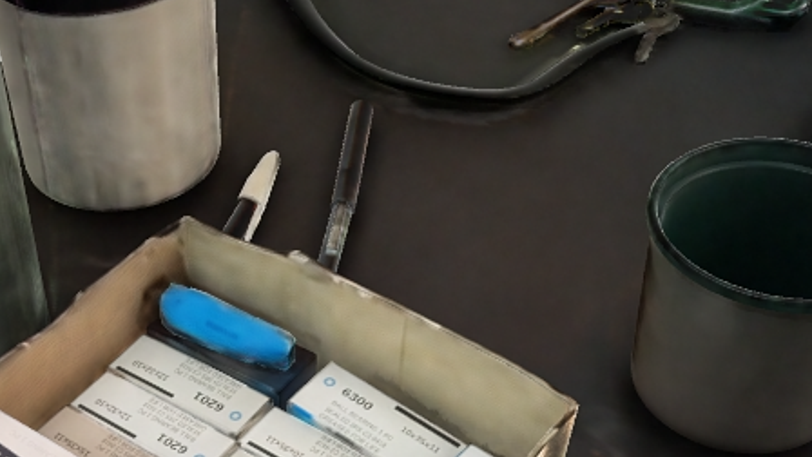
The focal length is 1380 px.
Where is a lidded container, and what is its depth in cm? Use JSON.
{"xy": [86, 149], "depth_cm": 50.3}
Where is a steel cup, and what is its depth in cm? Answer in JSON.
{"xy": [780, 218], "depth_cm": 43.8}
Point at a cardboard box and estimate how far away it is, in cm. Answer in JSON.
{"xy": [399, 347], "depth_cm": 38.0}
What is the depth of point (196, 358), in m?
0.41
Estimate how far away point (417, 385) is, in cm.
38.4
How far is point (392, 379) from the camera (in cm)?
38.9
